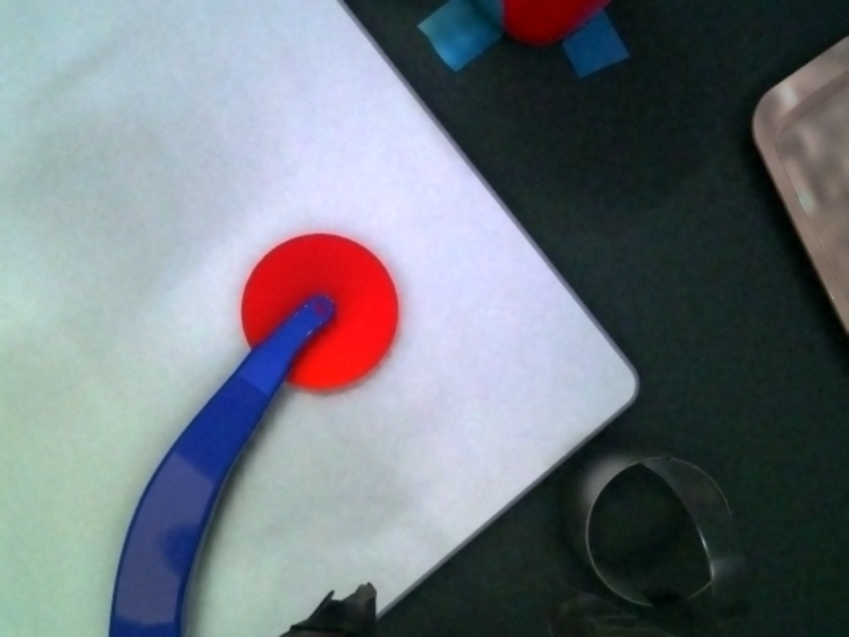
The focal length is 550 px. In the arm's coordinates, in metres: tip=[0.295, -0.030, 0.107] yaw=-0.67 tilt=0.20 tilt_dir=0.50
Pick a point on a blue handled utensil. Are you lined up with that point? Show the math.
Blue handled utensil: at (336, 311)
Going straight down, the gripper lands at: (429, 489)
Gap right in the image ≈ -0.037 m
Gap up in the image ≈ 0.073 m
Image right, in the arm's axes = (cos(yaw), sin(yaw)) = (cos(-0.67), sin(-0.67)) = (0.784, -0.621)
Image up, in the arm's axes = (-sin(yaw), cos(yaw)) = (0.621, 0.784)
Move = gap right * image right + gap up * image up = -0.037 * (0.784, -0.621) + 0.073 * (0.621, 0.784) = (0.016, 0.080) m
New position = tip + move = (0.295, -0.030) + (0.016, 0.080) = (0.311, 0.050) m
Distance to move = sqrt(0.016^2 + 0.080^2) = 0.082 m
Lined up (within 0.02 m)? 0.082 >= 0.02, so no
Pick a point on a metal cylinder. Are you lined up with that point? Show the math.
Metal cylinder: at (715, 558)
Going straight down, the gripper lands at: (429, 489)
Gap right in the image ≈ 0.079 m
Gap up in the image ≈ -0.003 m
Image right, in the arm's axes = (cos(yaw), sin(yaw)) = (cos(-0.67), sin(-0.67)) = (0.784, -0.621)
Image up, in the arm's axes = (-sin(yaw), cos(yaw)) = (0.621, 0.784)
Move = gap right * image right + gap up * image up = 0.079 * (0.784, -0.621) + (-0.003) * (0.621, 0.784) = (0.060, -0.051) m
New position = tip + move = (0.295, -0.030) + (0.060, -0.051) = (0.355, -0.081) m
Distance to move = sqrt(0.060^2 + (-0.051)^2) = 0.079 m
Lined up (within 0.02 m)? 0.079 >= 0.02, so no
